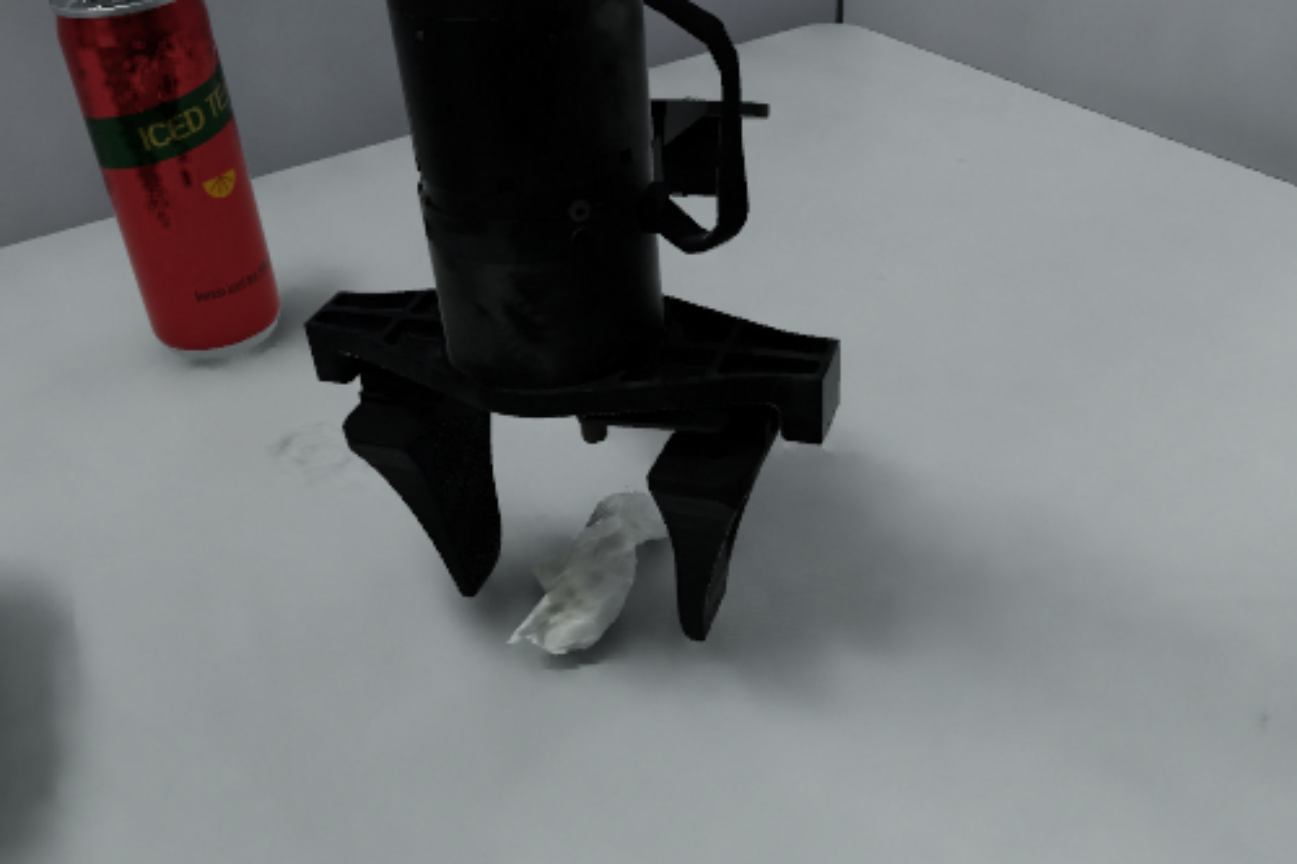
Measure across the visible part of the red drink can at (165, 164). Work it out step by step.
Actual span ~ 5.6 cm
Edge pixels: (104, 184), (240, 141)
Span in pixels = sqrt((240 - 104)**2 + (184 - 141)**2) = 143 px
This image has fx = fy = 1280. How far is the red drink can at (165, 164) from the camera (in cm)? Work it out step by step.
Depth = focal length * actual span / span in pixels = 1280 * 5.6 / 143 = 50.1 cm
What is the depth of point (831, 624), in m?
0.38
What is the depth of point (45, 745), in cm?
37.1
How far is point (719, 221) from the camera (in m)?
0.28
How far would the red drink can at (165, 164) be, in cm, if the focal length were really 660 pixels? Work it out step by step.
Depth = focal length * actual span / span in pixels = 660 * 5.6 / 143 = 25.8 cm
